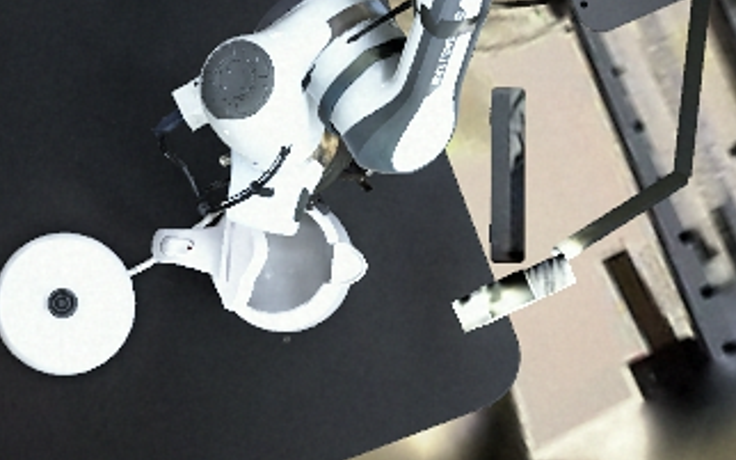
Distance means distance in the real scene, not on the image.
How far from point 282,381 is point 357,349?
0.08m

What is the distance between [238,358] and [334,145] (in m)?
0.45

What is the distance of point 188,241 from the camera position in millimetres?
4069

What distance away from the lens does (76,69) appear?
4235 mm

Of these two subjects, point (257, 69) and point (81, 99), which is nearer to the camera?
point (257, 69)

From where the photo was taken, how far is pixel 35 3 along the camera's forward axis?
4239mm

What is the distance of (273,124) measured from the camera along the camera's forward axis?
12.124 feet

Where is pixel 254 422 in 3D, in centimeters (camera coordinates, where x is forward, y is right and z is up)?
(421.6, -10.9, -18.5)

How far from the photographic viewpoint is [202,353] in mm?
4220

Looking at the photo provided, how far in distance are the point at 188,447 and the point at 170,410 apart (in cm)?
3.9

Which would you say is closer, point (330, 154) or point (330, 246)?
point (330, 154)

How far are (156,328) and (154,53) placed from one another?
0.872ft

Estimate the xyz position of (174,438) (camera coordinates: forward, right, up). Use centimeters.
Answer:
(421.7, -18.6, -20.1)

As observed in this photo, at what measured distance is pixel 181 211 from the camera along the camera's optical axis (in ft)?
13.87

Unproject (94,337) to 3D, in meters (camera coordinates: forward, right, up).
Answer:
(4.206, -0.263, -0.103)

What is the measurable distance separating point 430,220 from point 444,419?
19.2 centimetres

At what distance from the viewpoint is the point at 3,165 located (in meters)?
4.23

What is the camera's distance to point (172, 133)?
13.879 feet

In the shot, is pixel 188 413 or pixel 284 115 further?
pixel 188 413

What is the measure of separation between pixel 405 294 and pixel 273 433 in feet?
0.61

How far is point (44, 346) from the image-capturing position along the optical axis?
13.802 feet
